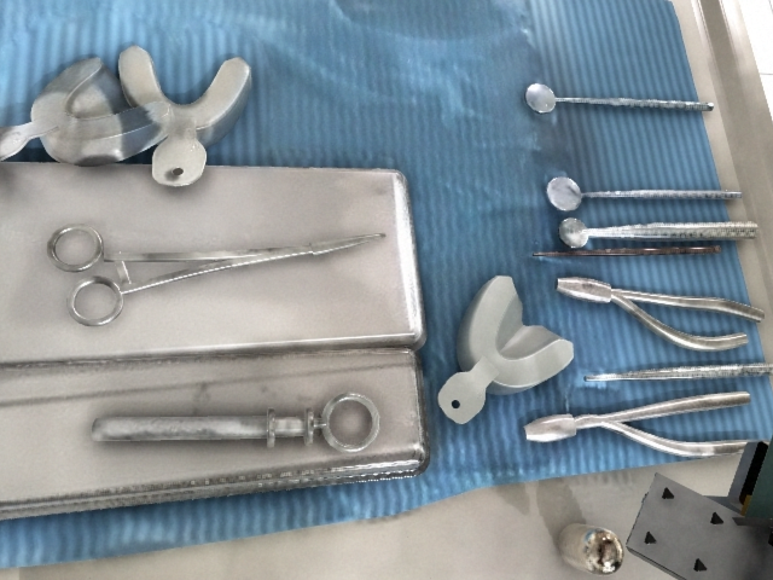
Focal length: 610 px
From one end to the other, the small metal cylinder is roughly 3.6 cm.
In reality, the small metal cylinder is 2.2 cm wide.
